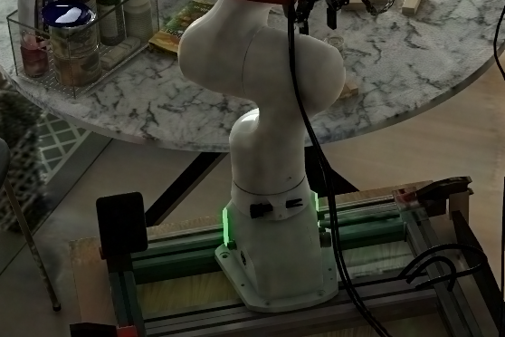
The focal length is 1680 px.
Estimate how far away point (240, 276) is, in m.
2.534
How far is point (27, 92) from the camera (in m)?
3.041
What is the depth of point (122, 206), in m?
2.548
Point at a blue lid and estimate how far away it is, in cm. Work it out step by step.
Position in the image: (73, 15)
Edges: (40, 15), (89, 11)
Span in pixels = √((89 - 40)² + (15 - 11)²) = 49 px
Actual span ≈ 8.7 cm
Distance from the camera = focal length · actual span / span in pixels = 1680 · 8.7 / 49 = 298.3 cm
